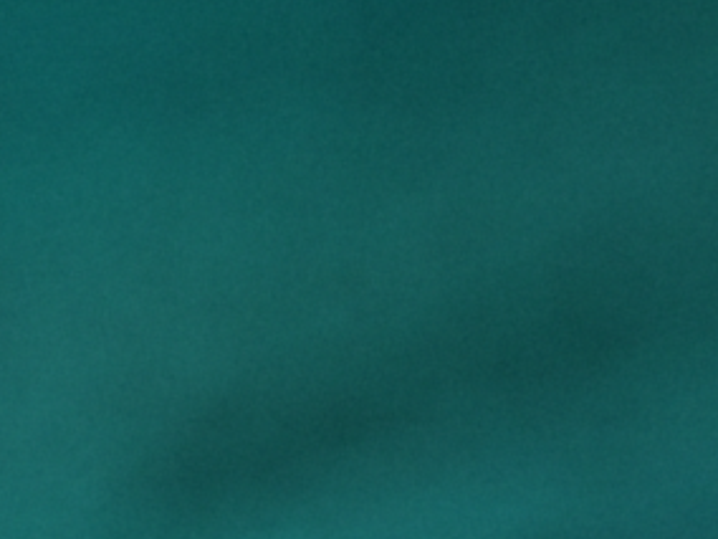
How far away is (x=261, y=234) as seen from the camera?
0.15 m

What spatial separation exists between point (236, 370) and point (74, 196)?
0.113 feet

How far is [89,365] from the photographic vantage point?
15.0 centimetres

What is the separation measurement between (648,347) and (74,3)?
0.10m

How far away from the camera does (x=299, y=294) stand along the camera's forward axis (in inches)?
5.84

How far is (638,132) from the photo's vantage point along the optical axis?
0.14m

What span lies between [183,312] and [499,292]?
4.7 centimetres

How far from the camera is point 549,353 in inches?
5.96

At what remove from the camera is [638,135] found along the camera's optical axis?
0.14 meters

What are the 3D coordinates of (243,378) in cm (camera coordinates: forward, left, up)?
(15.1, 1.8, -1.7)

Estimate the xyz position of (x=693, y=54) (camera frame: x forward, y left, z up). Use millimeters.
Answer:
(142, -47, 30)

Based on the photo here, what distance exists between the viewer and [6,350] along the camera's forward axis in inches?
5.87

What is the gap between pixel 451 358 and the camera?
0.496 ft

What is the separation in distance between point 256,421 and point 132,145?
1.77 inches

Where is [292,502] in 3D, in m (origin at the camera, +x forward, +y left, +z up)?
(0.156, 0.011, -0.037)

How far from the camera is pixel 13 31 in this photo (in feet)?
0.46
